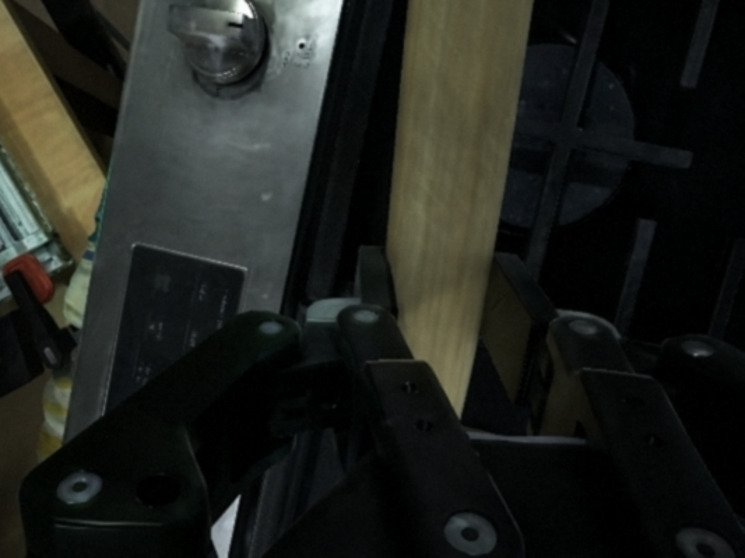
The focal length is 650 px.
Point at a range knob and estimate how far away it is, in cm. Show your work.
Position in the image: (207, 31)
Edges: (180, 41), (263, 41)
Span in the image = 263 − 180 = 83 px
Real span ≈ 5.0 cm
Depth = focal length × real span / span in the image = 650 × 5.0 / 83 = 39.2 cm
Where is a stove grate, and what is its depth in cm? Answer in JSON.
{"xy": [561, 136], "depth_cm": 37.2}
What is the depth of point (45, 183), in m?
0.595
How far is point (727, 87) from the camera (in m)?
0.421
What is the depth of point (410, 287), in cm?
16.3
